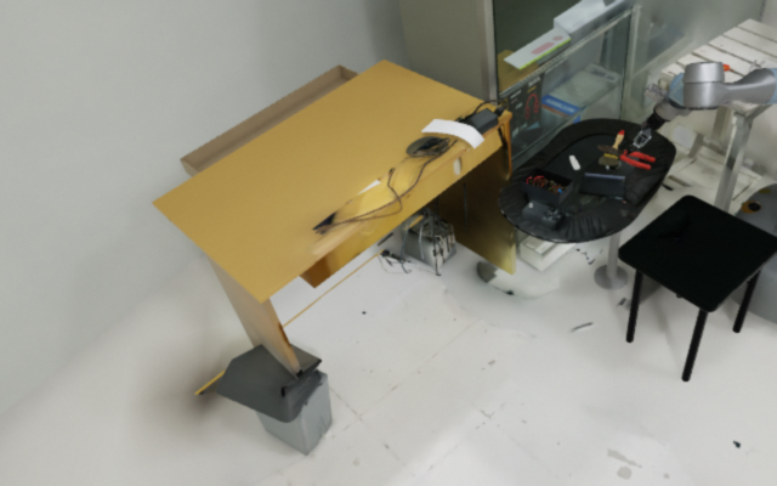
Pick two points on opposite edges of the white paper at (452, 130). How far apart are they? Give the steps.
True size ≈ 18.7 cm
Opposite edges: (429, 123), (484, 140)
Size in the image = √((484 − 429)² + (140 − 123)²) = 58 px
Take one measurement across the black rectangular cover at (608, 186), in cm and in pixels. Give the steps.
True size ≈ 14.3 cm
Opposite edges: (580, 184), (625, 188)
Size in the image = √((625 − 580)² + (188 − 184)²) = 45 px
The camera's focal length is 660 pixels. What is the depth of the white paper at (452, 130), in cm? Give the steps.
Depth = focal length × true size ÷ size in the image = 660 × 18.7 ÷ 58 = 212.8 cm
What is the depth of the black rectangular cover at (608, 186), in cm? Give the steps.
Depth = focal length × true size ÷ size in the image = 660 × 14.3 ÷ 45 = 209.7 cm
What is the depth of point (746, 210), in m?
2.28
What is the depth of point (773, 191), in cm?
232.1
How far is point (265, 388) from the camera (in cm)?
199.5
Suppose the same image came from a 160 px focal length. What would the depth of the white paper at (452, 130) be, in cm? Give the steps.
Depth = focal length × true size ÷ size in the image = 160 × 18.7 ÷ 58 = 51.6 cm
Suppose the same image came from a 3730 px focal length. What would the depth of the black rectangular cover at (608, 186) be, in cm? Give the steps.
Depth = focal length × true size ÷ size in the image = 3730 × 14.3 ÷ 45 = 1185.3 cm
